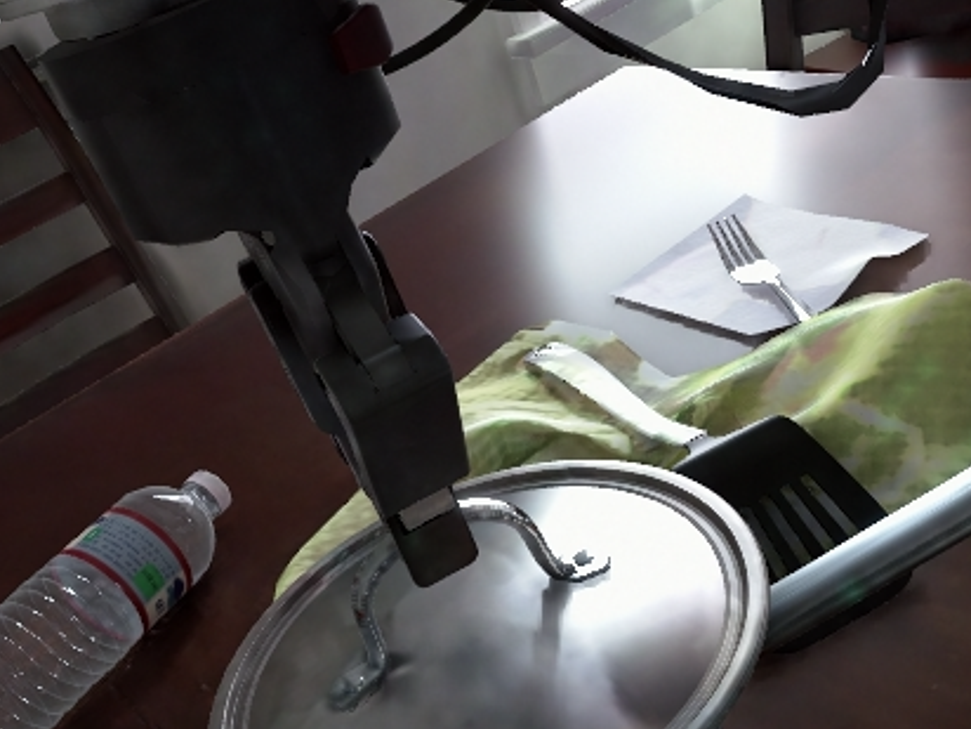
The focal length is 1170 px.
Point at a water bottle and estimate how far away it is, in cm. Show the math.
Location: (8, 713)
Edges: (40, 569), (118, 660)
Size in the image = sqrt((118 - 40)^2 + (660 - 569)^2) = 120 px
True size: about 6.3 cm
Distance from the camera = focal length * true size / size in the image = 1170 * 6.3 / 120 = 61.4 cm
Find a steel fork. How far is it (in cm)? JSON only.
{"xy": [762, 272], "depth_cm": 75.7}
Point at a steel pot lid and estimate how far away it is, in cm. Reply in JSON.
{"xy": [331, 687], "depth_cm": 38.6}
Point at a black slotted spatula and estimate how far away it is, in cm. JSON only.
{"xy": [743, 468], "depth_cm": 52.3}
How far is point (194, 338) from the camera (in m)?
0.985
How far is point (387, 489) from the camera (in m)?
0.300
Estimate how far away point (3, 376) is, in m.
1.489
